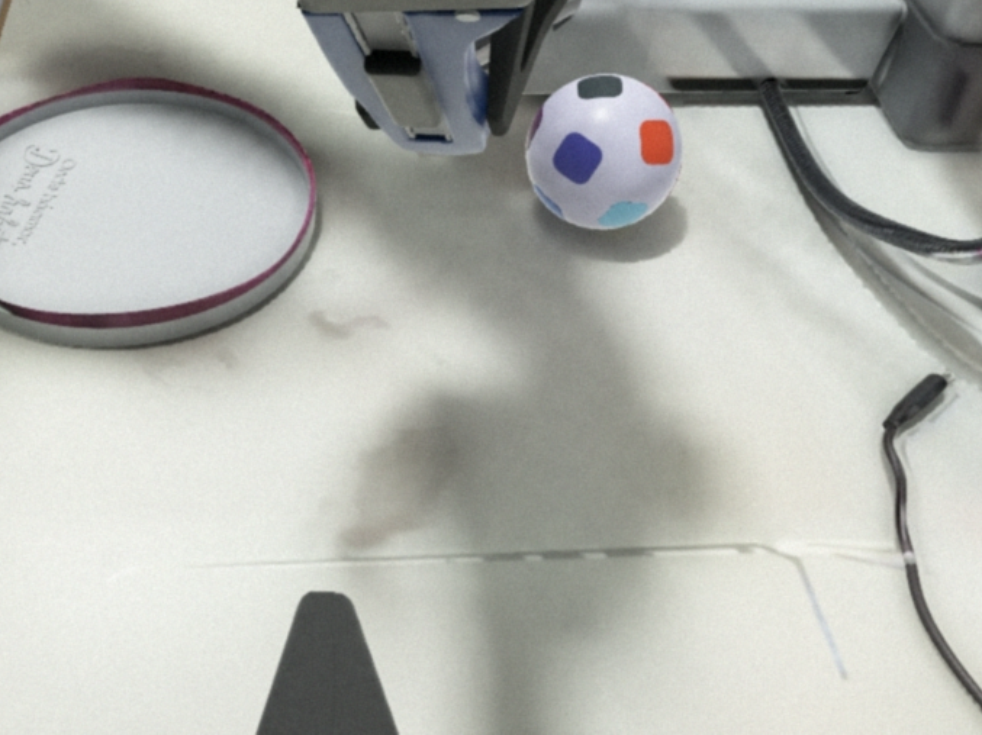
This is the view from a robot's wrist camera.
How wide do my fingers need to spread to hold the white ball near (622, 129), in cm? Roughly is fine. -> 6 centimeters
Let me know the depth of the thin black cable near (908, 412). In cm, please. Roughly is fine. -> 47 centimeters
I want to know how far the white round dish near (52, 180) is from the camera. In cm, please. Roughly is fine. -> 58 centimeters
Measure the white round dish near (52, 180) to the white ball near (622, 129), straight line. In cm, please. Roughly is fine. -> 26 centimeters
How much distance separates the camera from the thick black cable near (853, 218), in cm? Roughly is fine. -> 52 centimeters
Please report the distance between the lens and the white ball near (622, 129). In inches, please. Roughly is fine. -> 20 inches
